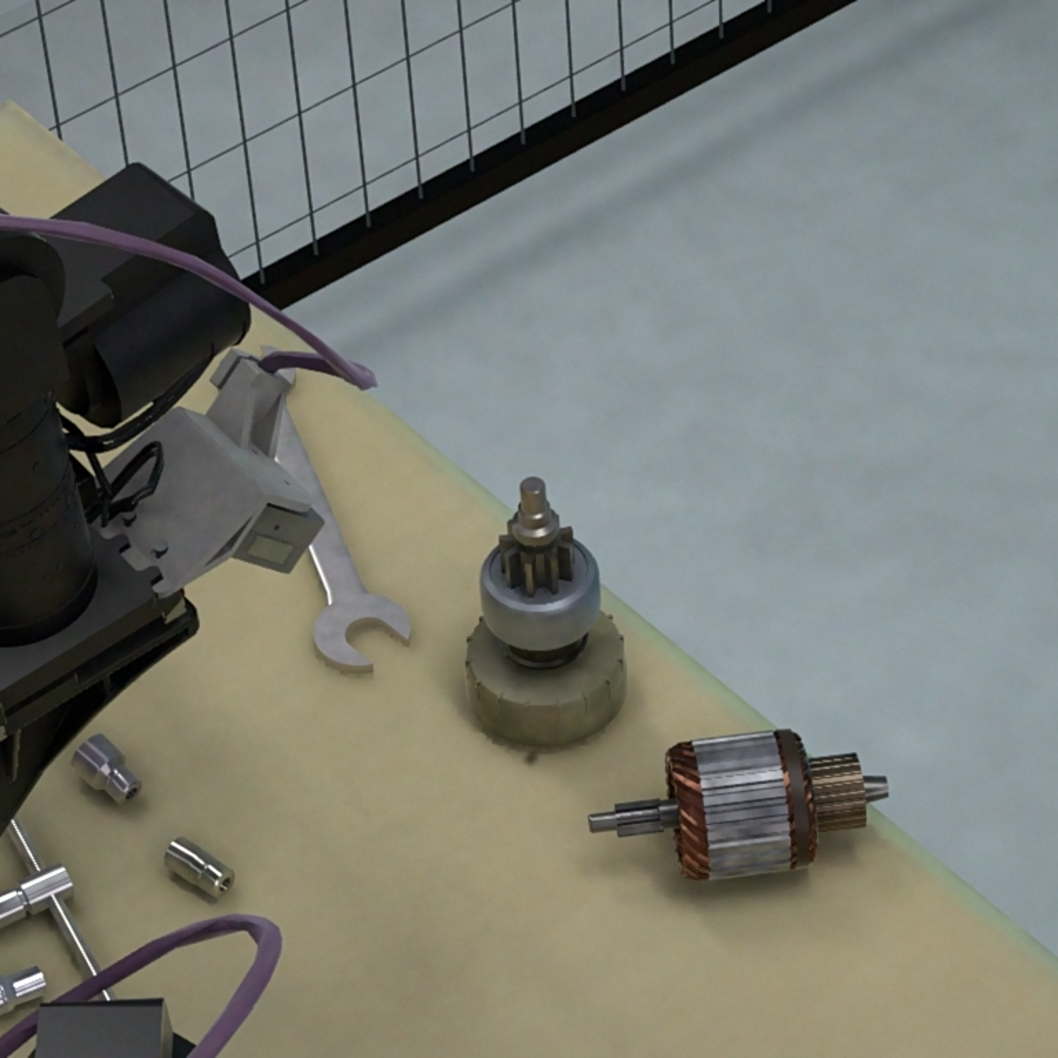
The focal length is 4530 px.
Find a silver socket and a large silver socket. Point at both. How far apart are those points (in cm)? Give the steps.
Silver socket: at (182, 860), depth ≈ 167.4 cm
Large silver socket: at (113, 777), depth ≈ 170.2 cm
Offset across the image ≈ 4.1 cm
Depth offset = 170.2 - 167.4 = 2.8 cm
Straight-line distance = √(offset across the image² + depth offset²) = √(4.1² + 2.8²) = 5.0 cm
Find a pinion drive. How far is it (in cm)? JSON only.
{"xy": [518, 671], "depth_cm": 171.2}
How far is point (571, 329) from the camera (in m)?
2.991
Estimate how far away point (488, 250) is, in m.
3.049
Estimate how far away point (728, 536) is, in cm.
285.3
